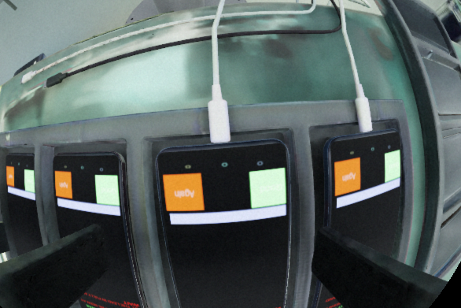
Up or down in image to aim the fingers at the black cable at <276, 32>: up
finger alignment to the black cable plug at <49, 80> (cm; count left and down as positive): [16.6, -11.3]
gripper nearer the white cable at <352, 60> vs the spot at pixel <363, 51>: white cable at <352, 60>
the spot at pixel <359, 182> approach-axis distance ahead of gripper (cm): 2.4
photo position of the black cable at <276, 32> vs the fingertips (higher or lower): higher
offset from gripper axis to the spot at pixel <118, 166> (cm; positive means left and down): [6.1, -3.7]
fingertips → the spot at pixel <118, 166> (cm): 8.3
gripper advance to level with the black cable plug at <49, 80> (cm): 5.9
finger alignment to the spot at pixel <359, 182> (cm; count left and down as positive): [-9.3, -2.5]
